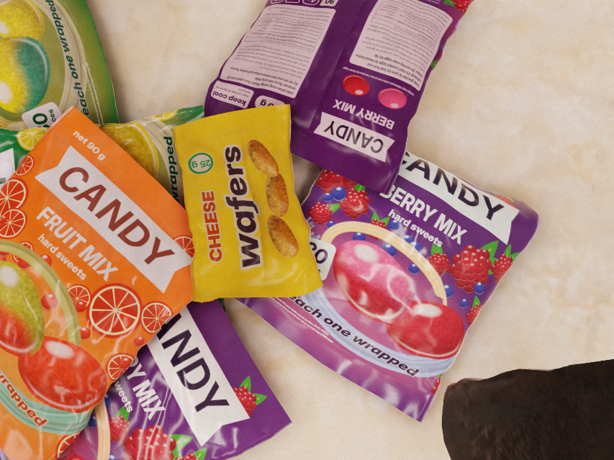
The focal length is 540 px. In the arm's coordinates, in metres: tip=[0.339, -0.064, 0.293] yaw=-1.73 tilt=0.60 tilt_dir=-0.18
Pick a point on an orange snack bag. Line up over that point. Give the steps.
Orange snack bag: pixel (47, 350)
Going straight down, the gripper lands at: (228, 347)
Gap right in the image ≈ -0.091 m
Gap up in the image ≈ -0.001 m
Image right, in the arm's axes = (cos(yaw), sin(yaw)) = (cos(-1.73), sin(-1.73)) = (-0.159, -0.987)
Image up, in the arm's axes = (-sin(yaw), cos(yaw)) = (0.987, -0.159)
Move = gap right * image right + gap up * image up = -0.091 * (-0.159, -0.987) + (-0.001) * (0.987, -0.159) = (0.013, 0.090) m
Target = tip + move = (0.339, -0.064) + (0.013, 0.090) = (0.352, 0.026) m
Distance to move = sqrt(0.013^2 + 0.090^2) = 0.091 m
Lined up to begin with (within 0.02 m)? 0.091 >= 0.02, so no
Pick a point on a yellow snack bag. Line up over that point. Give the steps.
Yellow snack bag: pixel (242, 174)
Going straight down, the gripper lands at: (228, 347)
Gap right in the image ≈ 0.007 m
Gap up in the image ≈ 0.095 m
Image right, in the arm's axes = (cos(yaw), sin(yaw)) = (cos(-1.73), sin(-1.73)) = (-0.159, -0.987)
Image up, in the arm's axes = (-sin(yaw), cos(yaw)) = (0.987, -0.159)
Move = gap right * image right + gap up * image up = 0.007 * (-0.159, -0.987) + 0.095 * (0.987, -0.159) = (0.093, -0.022) m
Target = tip + move = (0.339, -0.064) + (0.093, -0.022) = (0.432, -0.086) m
Distance to move = sqrt(0.093^2 + (-0.022)^2) = 0.096 m
Lined up to begin with (within 0.02 m)? 0.096 >= 0.02, so no
